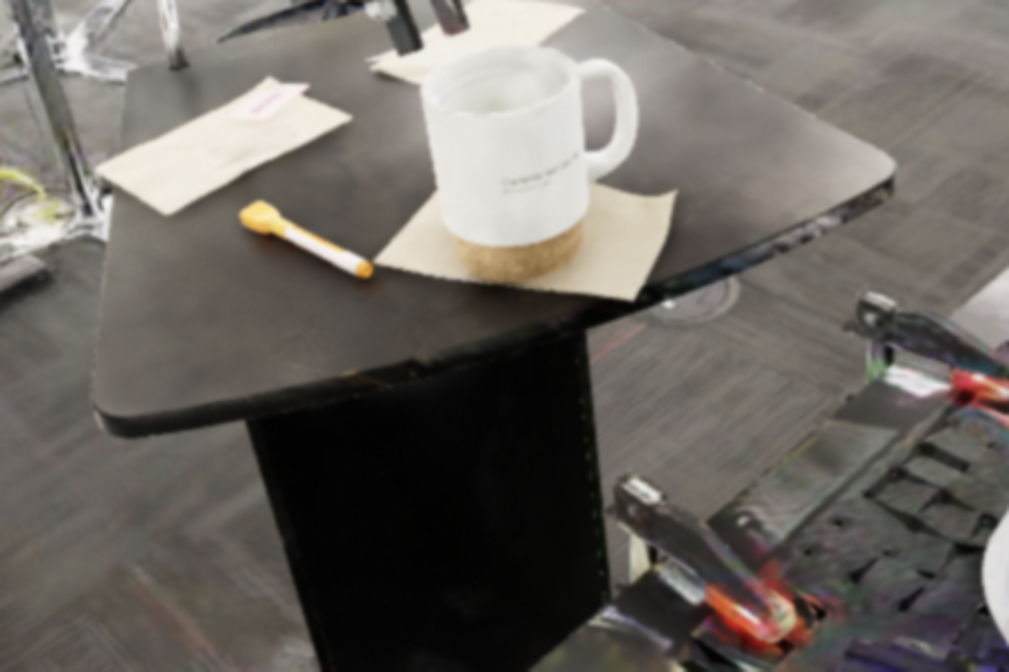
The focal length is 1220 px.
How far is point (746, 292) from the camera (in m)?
2.330
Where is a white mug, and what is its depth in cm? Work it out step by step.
Location: (509, 163)
Edges: (519, 45), (559, 270)
Size in pixels = √((559 − 519)² + (270 − 45)²) = 229 px
Real size ≈ 13.3 cm
Depth = focal length × real size / size in pixels = 1220 × 13.3 / 229 = 70.9 cm
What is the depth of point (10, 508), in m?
2.068
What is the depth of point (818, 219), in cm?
73.1
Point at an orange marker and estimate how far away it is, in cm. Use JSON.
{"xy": [344, 258], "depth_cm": 74.1}
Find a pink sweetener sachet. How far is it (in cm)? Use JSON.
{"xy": [265, 100], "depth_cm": 95.6}
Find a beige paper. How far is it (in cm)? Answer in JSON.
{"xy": [630, 242], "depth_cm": 72.8}
